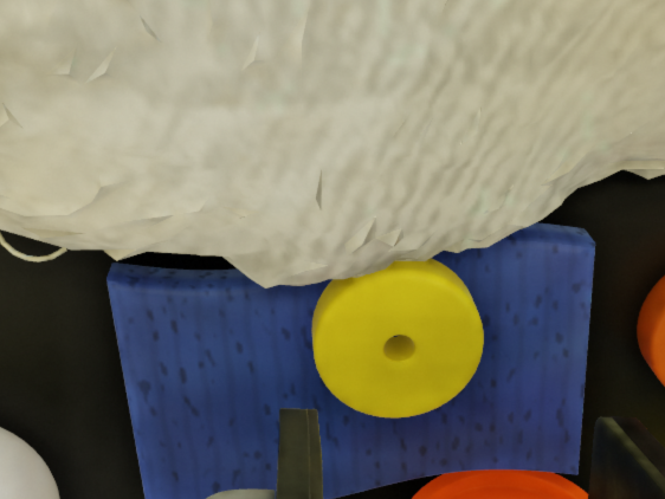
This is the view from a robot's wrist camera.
Who's farther from the camera here, the spot at (420, 472) or the yellow disc located at (374, 308)?

Farther: the spot at (420, 472)

Report the depth value at the spot at (155, 144). I need it in inches.

6.2 inches from the camera.

How far does the spot at (143, 47) lie from the point of view of this shot? I need it in inches.

About 6.0 inches from the camera.

Can you tell how far the spot at (233, 194) is from the camera? I need it in inches.

Estimated at 6.5 inches.

